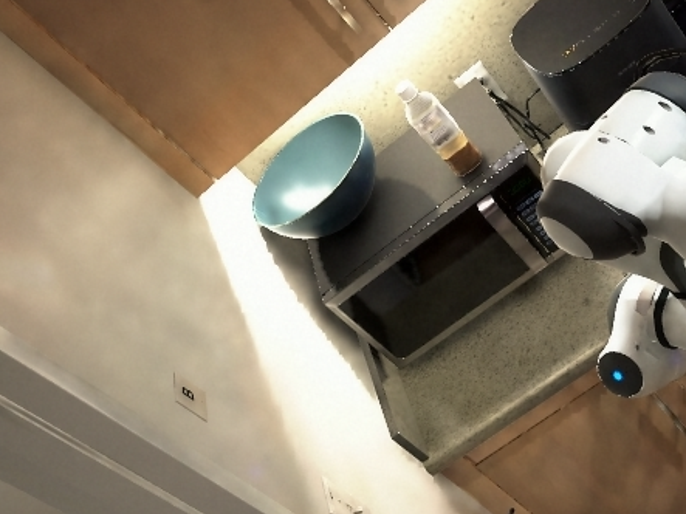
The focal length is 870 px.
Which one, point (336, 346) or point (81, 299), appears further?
point (336, 346)

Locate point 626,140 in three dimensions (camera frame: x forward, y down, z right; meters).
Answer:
(0.891, -0.117, 0.284)

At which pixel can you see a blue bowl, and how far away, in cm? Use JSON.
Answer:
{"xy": [310, 205], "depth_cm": 189.5}

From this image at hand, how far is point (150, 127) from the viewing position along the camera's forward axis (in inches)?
58.78

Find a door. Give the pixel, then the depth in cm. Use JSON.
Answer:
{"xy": [644, 457], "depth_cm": 181.4}

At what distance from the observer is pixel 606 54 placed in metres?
1.601

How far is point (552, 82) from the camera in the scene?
1660 millimetres

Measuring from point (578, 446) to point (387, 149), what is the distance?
726mm

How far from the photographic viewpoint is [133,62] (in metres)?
1.424

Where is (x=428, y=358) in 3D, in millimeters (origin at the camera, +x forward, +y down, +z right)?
(1829, 212, 178)

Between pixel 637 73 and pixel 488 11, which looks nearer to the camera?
pixel 637 73

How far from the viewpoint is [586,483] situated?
1828 millimetres

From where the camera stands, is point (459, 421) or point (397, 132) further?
point (397, 132)

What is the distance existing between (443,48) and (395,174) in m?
0.287

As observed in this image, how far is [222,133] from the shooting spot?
1525 mm

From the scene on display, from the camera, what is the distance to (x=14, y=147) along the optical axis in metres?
1.146

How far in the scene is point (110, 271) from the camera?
3.747ft

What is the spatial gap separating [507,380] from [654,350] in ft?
1.470

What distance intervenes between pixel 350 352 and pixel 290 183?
40.6 centimetres

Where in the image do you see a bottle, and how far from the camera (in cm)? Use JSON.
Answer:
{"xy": [442, 140], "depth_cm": 158.2}
